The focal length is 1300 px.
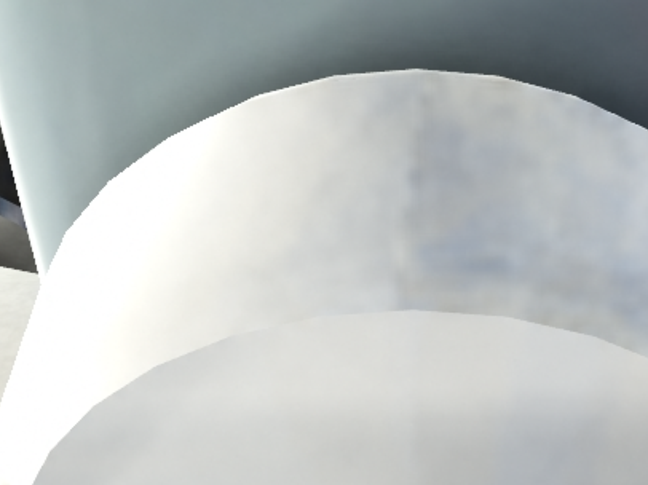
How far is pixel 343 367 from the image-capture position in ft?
0.304

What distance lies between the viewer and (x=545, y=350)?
0.297 ft

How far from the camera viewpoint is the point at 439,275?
0.089 meters

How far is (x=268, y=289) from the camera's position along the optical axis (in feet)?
0.299

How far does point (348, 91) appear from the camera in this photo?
0.103m

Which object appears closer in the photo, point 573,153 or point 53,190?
point 573,153

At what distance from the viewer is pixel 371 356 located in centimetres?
9.2

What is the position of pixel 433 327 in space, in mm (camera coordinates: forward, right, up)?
(90, 8, -6)

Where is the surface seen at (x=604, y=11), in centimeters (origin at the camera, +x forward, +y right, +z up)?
(11.8, 2.6, 2.1)

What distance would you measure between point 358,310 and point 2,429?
0.111 feet

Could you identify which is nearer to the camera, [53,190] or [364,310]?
[364,310]

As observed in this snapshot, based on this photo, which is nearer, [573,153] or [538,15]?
[573,153]

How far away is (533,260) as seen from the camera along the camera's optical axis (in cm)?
9.0

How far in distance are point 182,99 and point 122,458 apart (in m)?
0.041

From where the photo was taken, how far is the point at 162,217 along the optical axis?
0.100m

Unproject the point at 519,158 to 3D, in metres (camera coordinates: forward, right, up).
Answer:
(0.096, 0.015, 0.006)

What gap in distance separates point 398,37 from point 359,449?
0.139ft

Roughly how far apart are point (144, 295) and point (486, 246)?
0.025m

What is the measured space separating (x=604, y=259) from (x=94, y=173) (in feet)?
0.204

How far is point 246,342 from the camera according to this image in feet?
0.301
